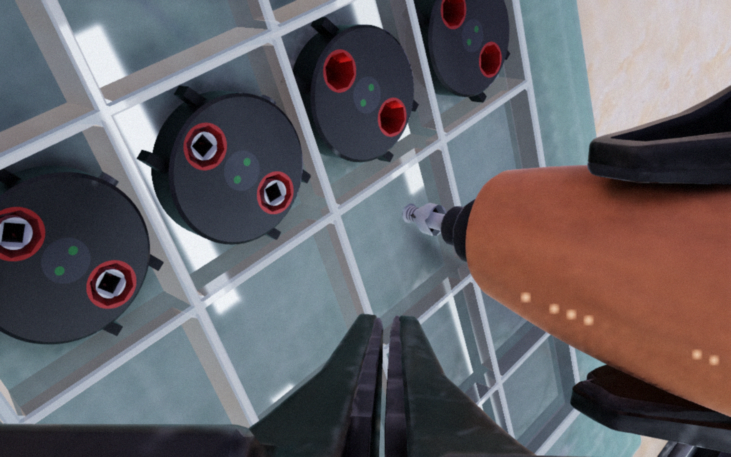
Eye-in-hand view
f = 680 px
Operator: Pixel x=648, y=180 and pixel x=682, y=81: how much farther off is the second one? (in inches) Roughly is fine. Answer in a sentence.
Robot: It's 12 in deeper.
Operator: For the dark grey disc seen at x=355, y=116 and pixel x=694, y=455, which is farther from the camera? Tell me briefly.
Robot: Looks like pixel x=694, y=455.
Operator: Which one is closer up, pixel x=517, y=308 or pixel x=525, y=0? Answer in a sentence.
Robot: Pixel x=517, y=308 is closer.
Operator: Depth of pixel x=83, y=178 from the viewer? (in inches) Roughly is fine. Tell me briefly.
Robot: Estimated at 7 in.
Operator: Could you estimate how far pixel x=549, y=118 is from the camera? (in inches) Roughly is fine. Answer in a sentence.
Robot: The camera is 13 in from pixel x=549, y=118.
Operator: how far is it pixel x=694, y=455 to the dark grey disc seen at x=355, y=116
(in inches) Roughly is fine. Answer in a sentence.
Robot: They're about 19 in apart.
